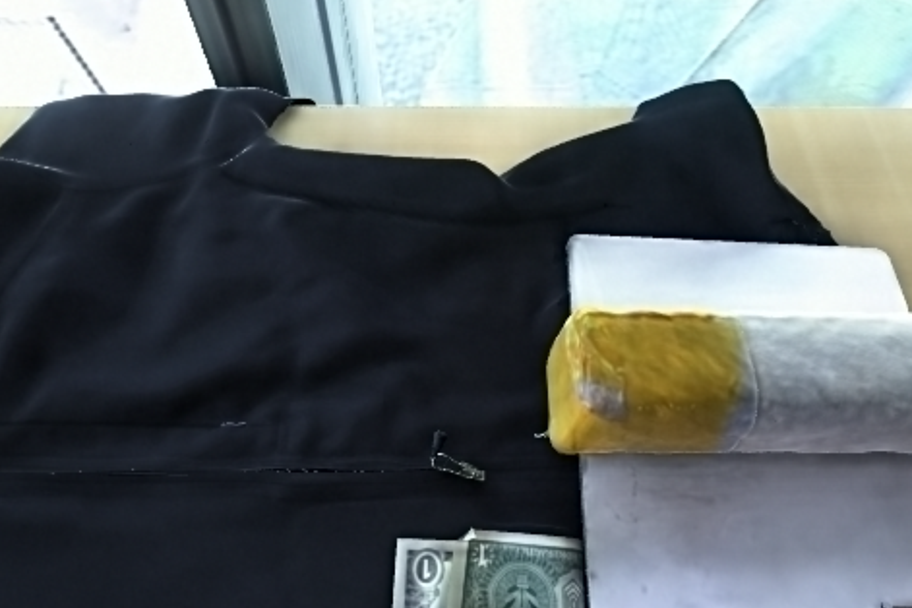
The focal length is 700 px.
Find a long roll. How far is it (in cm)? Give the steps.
Position in the image: (647, 355)
Endpoints: (866, 450), (867, 313)
Size in the image = sqrt((867 - 866)^2 + (450 - 313)^2) = 137 px
Actual size: about 6.7 cm
Depth = focal length * actual size / size in the image = 700 * 6.7 / 137 = 34.2 cm
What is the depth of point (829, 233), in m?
0.45
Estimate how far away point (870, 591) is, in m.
0.32
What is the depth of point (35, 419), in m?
0.36
